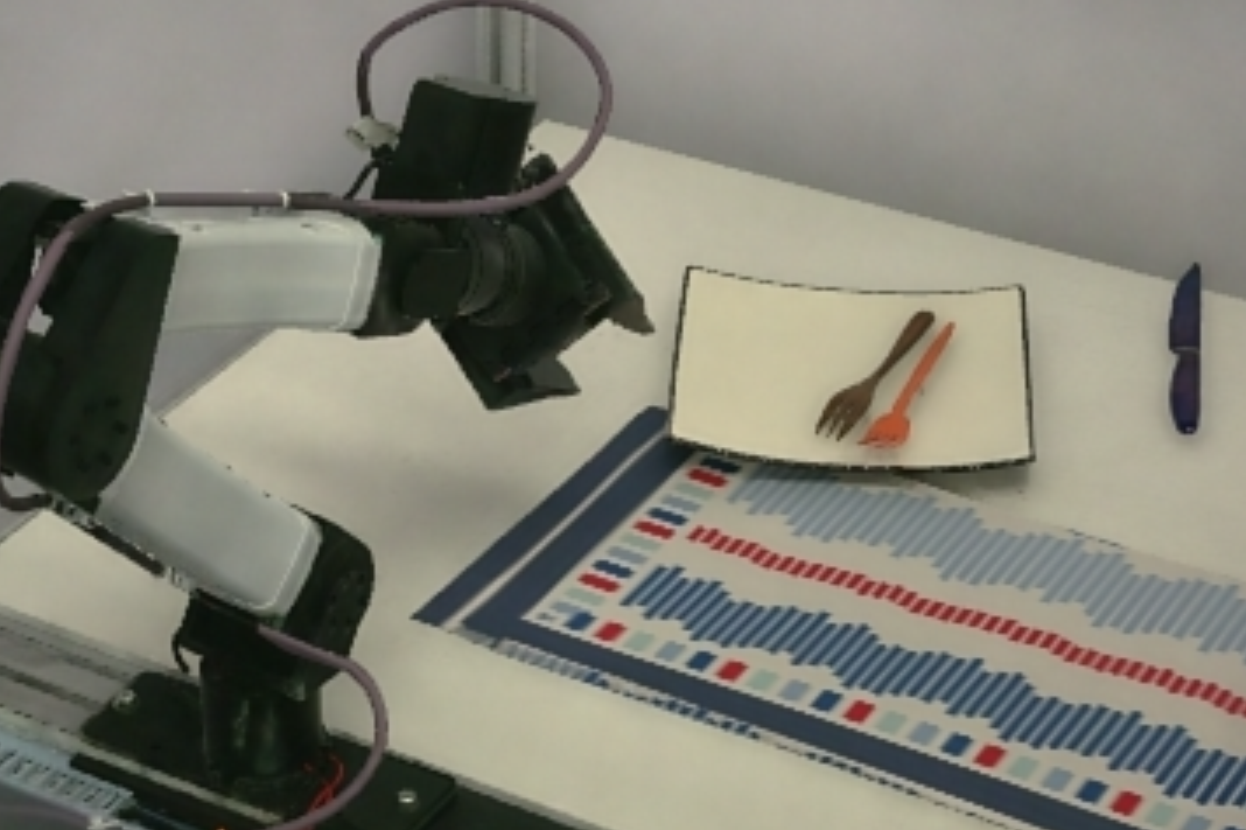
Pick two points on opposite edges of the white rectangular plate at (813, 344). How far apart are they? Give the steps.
Physical span ≈ 21.7 cm
Edge pixels: (672, 364), (1031, 384)
Span in pixels = √((1031 - 672)² + (384 - 364)²) = 360 px
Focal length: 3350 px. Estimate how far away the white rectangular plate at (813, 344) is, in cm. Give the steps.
Distance = focal length · physical span / span in pixels = 3350 · 21.7 / 360 = 201.9 cm
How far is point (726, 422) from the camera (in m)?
2.022
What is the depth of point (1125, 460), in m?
2.000
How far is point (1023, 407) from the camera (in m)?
2.020
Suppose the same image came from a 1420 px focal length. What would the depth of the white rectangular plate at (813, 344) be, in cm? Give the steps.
Distance = focal length · physical span / span in pixels = 1420 · 21.7 / 360 = 85.6 cm
